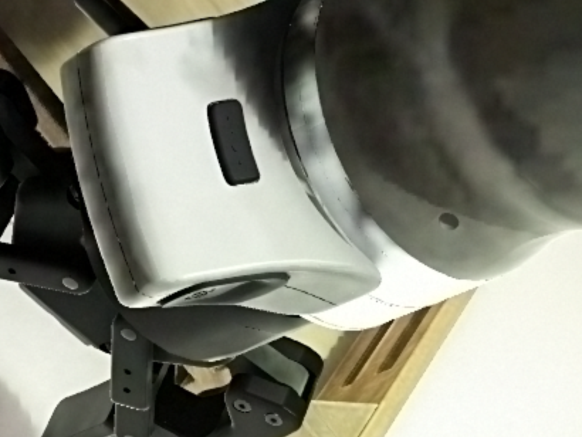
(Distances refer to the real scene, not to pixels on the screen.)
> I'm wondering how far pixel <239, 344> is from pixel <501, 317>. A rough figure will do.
My estimate is 38 cm.
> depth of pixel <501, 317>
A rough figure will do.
It's roughly 94 cm from the lens.
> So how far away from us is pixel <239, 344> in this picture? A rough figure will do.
Its depth is about 58 cm.
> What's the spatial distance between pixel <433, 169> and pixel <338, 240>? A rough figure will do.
That's roughly 3 cm.
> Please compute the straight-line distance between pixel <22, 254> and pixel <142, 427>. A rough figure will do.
Just about 8 cm.
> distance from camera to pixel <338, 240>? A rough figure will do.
51 cm, roughly.
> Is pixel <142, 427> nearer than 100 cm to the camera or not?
Yes
